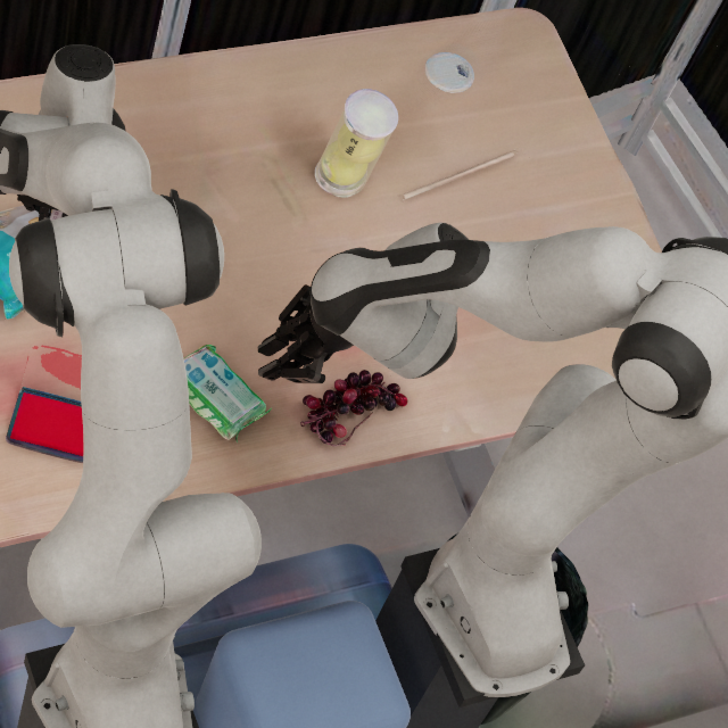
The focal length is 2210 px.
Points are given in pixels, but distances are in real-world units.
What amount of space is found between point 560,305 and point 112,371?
46.9cm

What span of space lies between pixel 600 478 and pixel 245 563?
15.81 inches

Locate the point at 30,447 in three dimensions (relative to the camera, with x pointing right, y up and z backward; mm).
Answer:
(-423, -106, -2798)

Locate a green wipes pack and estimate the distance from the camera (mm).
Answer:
(207, 382), 2869 mm

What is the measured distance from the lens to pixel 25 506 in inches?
108.72

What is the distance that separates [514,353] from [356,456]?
11.55 inches

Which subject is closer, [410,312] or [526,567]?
[410,312]

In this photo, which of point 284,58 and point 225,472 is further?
point 284,58

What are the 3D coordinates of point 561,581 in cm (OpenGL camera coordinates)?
(30.7, -33.9, -343.9)

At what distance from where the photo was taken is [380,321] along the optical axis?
8.121ft

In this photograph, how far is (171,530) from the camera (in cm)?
233.0

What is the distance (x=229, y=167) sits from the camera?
3.105 metres

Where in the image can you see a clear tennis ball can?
(346, 178)

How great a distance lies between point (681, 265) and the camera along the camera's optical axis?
89.52 inches

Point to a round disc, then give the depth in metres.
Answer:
(456, 68), 3.290 metres

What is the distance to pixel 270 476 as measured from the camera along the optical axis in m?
2.860

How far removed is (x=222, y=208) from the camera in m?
3.066

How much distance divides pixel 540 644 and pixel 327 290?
0.560 m

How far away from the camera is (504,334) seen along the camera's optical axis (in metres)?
3.057

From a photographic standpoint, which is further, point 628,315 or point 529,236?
point 529,236
